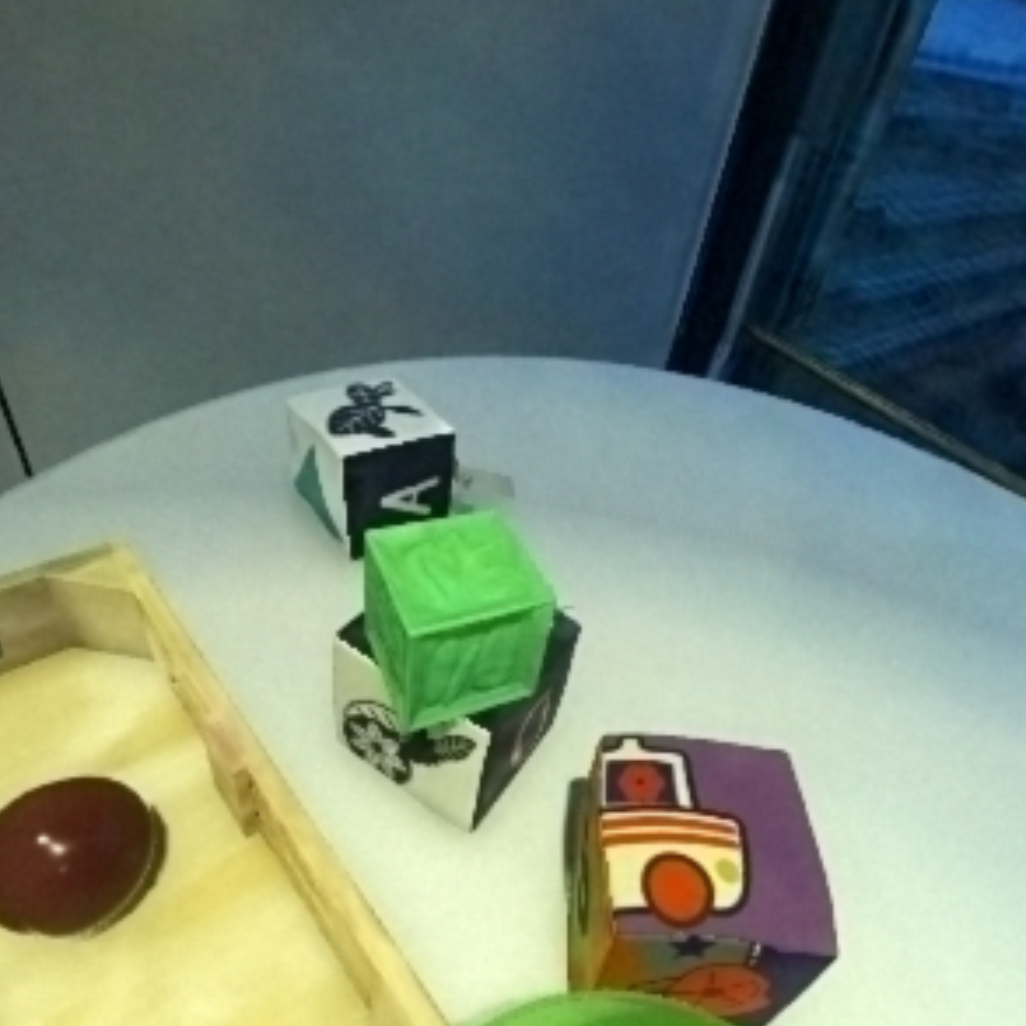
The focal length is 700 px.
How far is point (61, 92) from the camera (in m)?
0.631
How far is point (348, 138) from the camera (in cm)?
77.7
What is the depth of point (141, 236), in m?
0.730
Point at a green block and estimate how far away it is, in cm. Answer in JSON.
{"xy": [456, 583], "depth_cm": 24.5}
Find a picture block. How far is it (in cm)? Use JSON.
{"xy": [737, 873], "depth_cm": 22.5}
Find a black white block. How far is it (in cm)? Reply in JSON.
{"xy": [460, 761], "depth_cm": 27.7}
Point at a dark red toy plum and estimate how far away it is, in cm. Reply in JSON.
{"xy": [57, 845], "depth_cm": 23.4}
